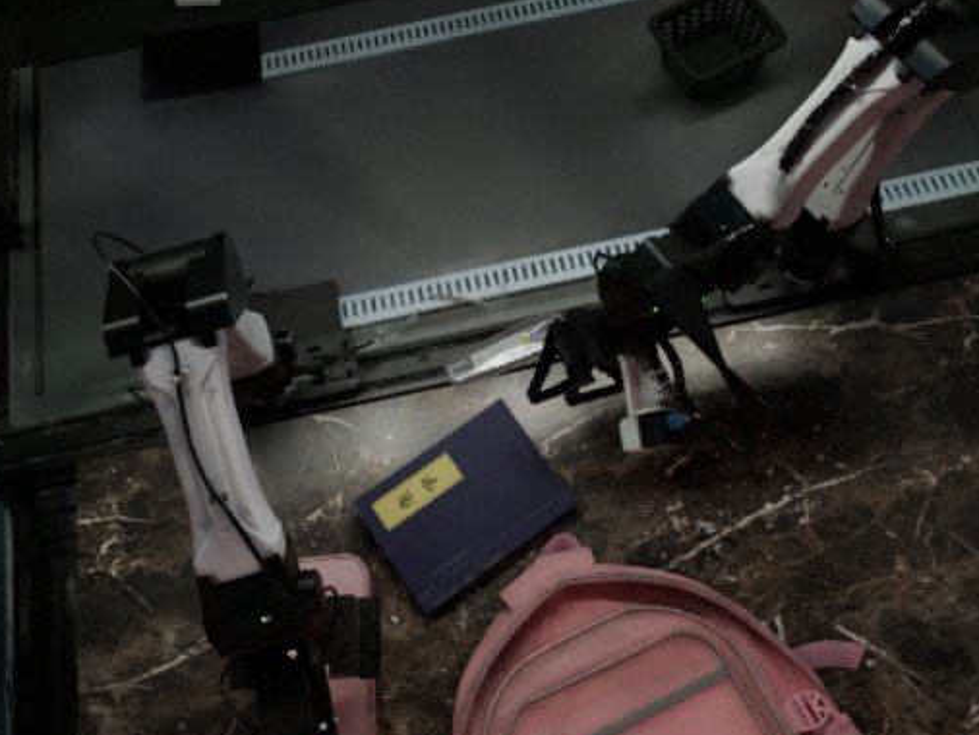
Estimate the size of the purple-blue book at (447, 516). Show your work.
True size ≈ 18.6 cm
Endpoints: (389, 558), (540, 452)
Size in pixels = √((540 - 389)² + (558 - 452)²) = 184 px
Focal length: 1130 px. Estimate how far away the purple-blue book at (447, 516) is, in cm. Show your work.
Distance = focal length · true size / size in pixels = 1130 · 18.6 / 184 = 114.2 cm
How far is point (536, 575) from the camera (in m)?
1.091
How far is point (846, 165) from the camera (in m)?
1.061
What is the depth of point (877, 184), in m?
1.097
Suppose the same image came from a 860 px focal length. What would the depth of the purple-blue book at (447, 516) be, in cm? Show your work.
Distance = focal length · true size / size in pixels = 860 · 18.6 / 184 = 86.9 cm
